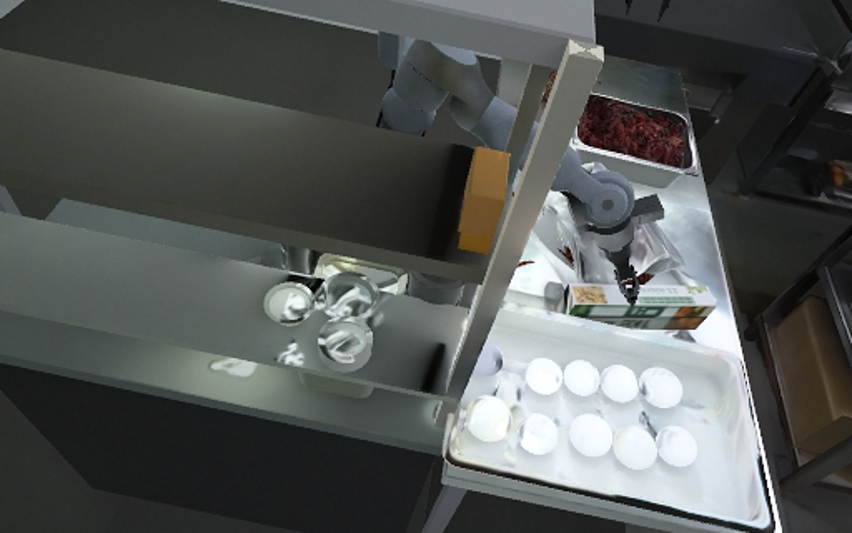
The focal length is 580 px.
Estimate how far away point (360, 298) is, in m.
1.03
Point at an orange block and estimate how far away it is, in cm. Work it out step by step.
Position in the image: (476, 207)
Opposite edges: (477, 234), (494, 150)
Span in the image = √((494 − 477)² + (234 − 150)²) = 86 px
True span ≈ 10.6 cm
Distance = focal length × true span / span in the image = 580 × 10.6 / 86 = 71.5 cm
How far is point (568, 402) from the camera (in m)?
1.14
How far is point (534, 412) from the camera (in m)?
1.12
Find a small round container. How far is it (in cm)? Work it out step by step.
Position in the image: (351, 332)
Opposite edges: (345, 316), (345, 372)
Span in the image = 372 − 316 = 56 px
True span ≈ 9.4 cm
Distance = focal length × true span / span in the image = 580 × 9.4 / 56 = 97.4 cm
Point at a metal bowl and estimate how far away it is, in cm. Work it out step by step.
Position in the image: (348, 290)
Opposite edges: (317, 293), (379, 296)
Span in the image = √((379 − 317)² + (296 − 293)²) = 62 px
True span ≈ 10.7 cm
Distance = focal length × true span / span in the image = 580 × 10.7 / 62 = 100.1 cm
